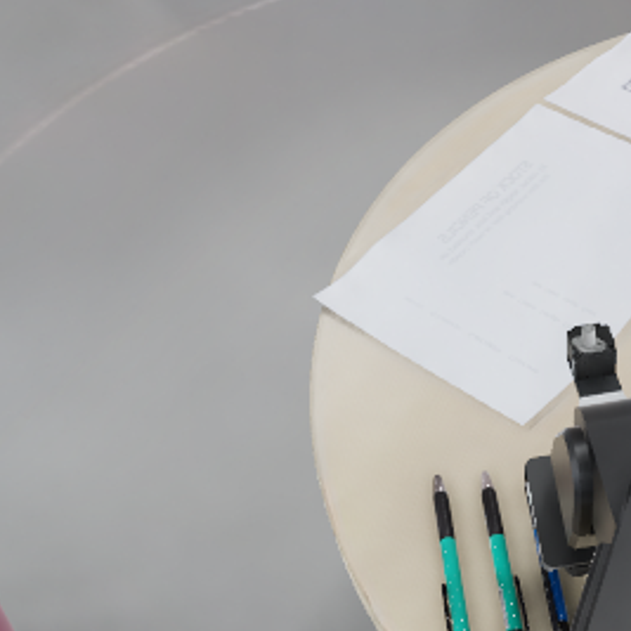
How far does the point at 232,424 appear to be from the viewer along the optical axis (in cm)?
177.5

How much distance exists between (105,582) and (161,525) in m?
0.120

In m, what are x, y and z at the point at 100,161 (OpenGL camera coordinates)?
(-0.428, 0.302, -2.300)

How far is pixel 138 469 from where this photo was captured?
5.729 ft

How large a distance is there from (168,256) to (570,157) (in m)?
1.227

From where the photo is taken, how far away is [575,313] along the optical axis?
829 millimetres

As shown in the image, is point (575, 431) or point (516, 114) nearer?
point (575, 431)

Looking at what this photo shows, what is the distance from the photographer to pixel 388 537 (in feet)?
2.372

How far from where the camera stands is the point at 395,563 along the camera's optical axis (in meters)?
0.708

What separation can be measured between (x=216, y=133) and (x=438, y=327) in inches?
60.39

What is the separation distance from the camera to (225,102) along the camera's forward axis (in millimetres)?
2367

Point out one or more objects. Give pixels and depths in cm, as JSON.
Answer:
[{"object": "green writing utensil", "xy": [462, 625], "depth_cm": 65.7}, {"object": "white paper sheet", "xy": [462, 306], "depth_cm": 85.4}]

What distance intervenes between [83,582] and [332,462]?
96.1 cm

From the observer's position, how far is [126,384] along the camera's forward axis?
1.876m

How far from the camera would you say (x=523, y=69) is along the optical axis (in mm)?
2280

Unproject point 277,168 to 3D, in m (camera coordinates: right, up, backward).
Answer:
(-0.070, 0.281, -2.194)
